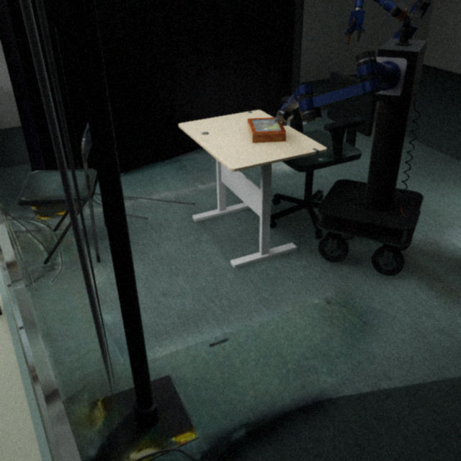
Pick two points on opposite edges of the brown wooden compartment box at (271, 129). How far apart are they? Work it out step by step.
Actual span ≈ 21.8 cm
Endpoints: (248, 130), (285, 129)
Span in the image = √((285 − 248)² + (130 − 129)²) = 37 px
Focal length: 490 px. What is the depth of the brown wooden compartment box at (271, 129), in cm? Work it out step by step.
Depth = focal length × actual span / span in the image = 490 × 21.8 / 37 = 288.7 cm
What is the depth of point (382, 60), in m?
2.268
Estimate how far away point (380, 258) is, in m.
2.811
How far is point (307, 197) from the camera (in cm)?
335.1
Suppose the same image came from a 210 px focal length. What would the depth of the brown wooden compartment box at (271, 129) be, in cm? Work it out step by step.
Depth = focal length × actual span / span in the image = 210 × 21.8 / 37 = 123.7 cm
